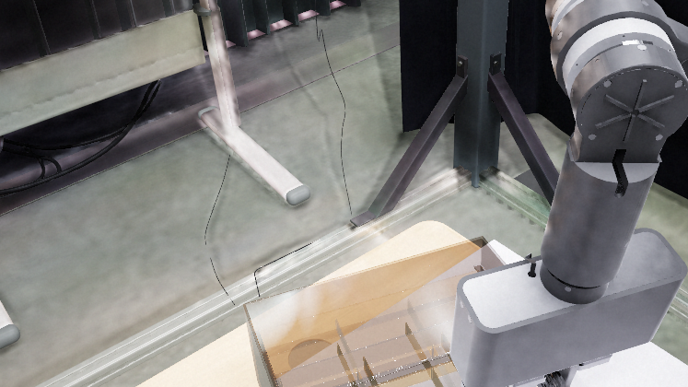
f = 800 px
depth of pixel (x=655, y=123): 0.40 m
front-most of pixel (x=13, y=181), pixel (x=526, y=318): pixel (x=526, y=318)
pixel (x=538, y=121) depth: 2.21 m
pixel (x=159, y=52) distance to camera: 2.03 m
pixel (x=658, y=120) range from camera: 0.40 m
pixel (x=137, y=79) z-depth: 2.02 m
